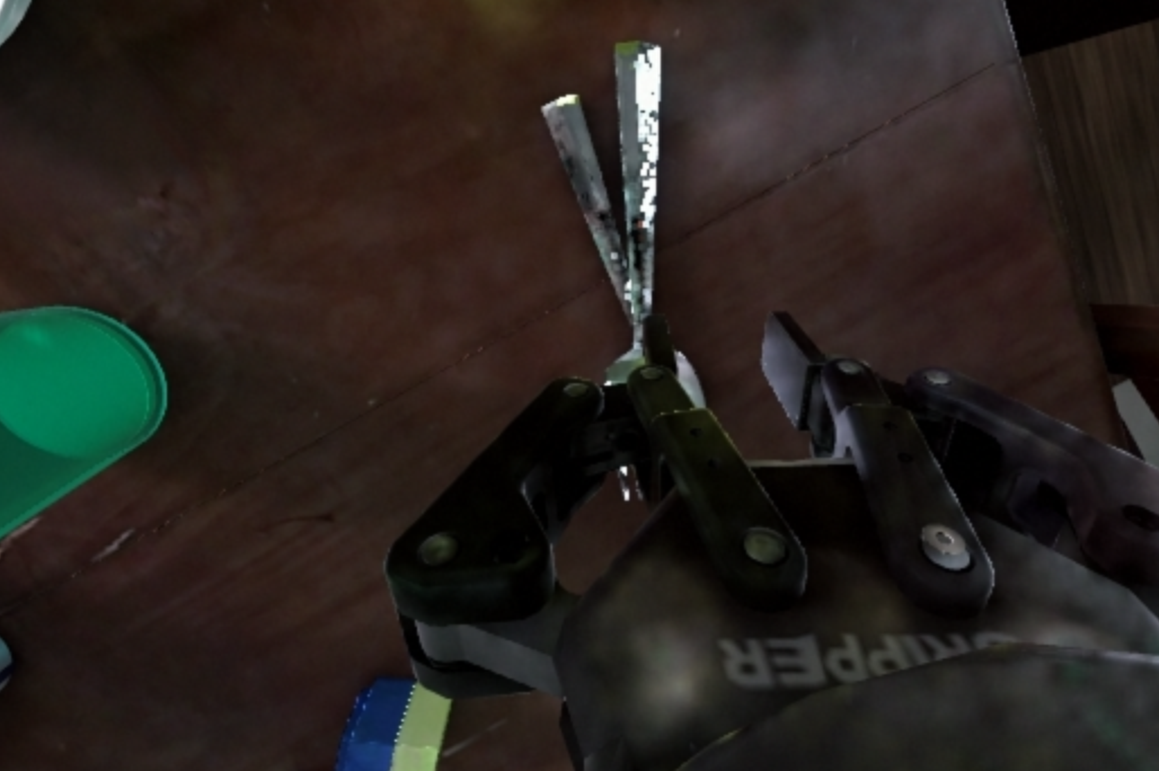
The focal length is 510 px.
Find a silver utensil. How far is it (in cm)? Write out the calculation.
Position in the image: (580, 174)
Edge pixels: (558, 99), (633, 323)
Size in pixels = sqrt((633 - 558)^2 + (323 - 99)^2) = 236 px
True size: about 9.3 cm
Depth = focal length * true size / size in pixels = 510 * 9.3 / 236 = 20.1 cm
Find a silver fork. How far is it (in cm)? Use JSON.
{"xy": [643, 109], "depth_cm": 20.0}
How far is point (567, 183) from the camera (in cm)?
20.9
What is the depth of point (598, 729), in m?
0.058
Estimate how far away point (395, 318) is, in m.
0.215
